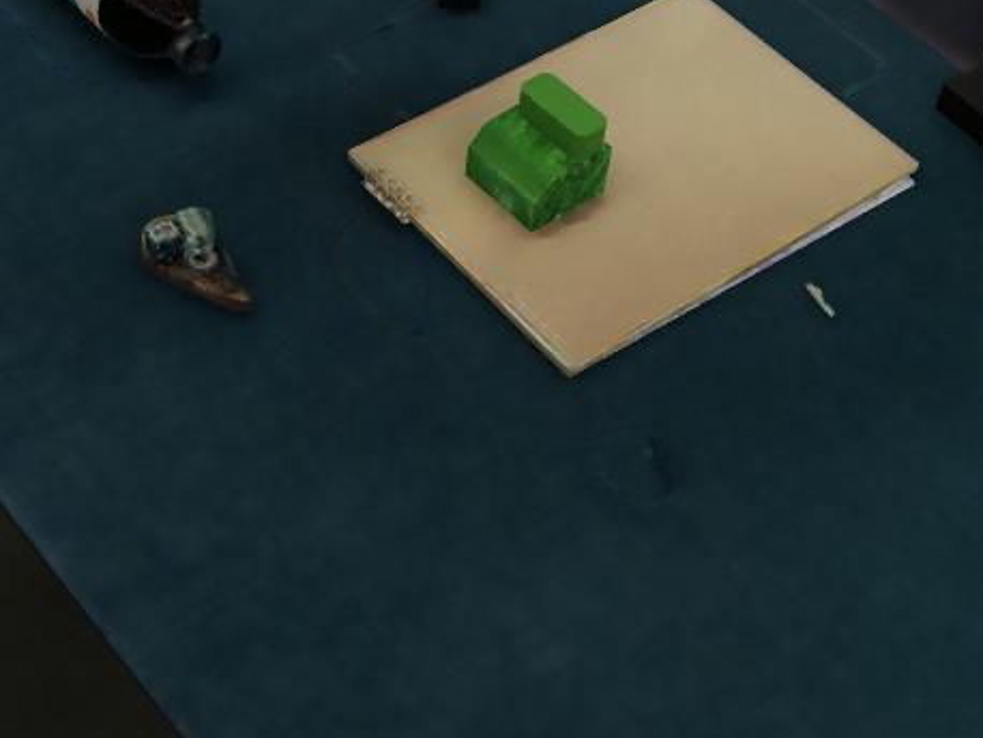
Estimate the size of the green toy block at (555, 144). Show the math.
Real size ≈ 7.9 cm
Edge pixels: (500, 203), (592, 107)
Size in the image = √((592 - 500)² + (203 - 107)²) = 133 px
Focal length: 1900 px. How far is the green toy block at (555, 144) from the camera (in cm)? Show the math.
Depth = focal length · real size / size in the image = 1900 · 7.9 / 133 = 112.9 cm
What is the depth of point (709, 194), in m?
1.173
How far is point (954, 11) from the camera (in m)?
1.484
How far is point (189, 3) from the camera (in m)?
1.185
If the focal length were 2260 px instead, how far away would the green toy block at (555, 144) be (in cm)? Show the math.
Depth = focal length · real size / size in the image = 2260 · 7.9 / 133 = 134.2 cm
